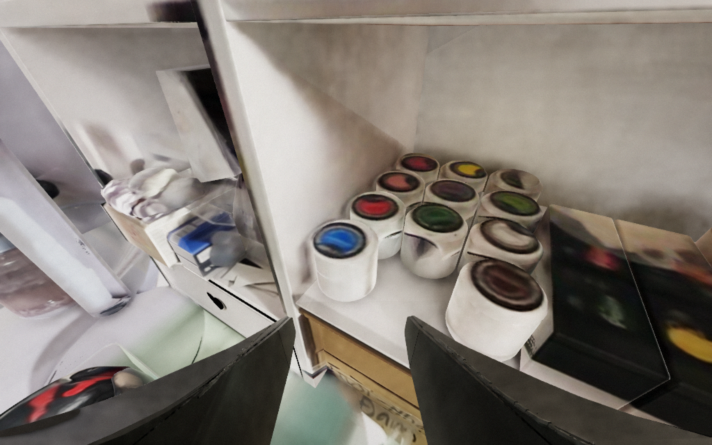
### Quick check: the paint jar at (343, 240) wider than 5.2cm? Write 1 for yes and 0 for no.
0

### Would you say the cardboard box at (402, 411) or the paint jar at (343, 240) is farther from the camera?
cardboard box

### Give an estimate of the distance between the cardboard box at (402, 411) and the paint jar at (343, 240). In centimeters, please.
15.3

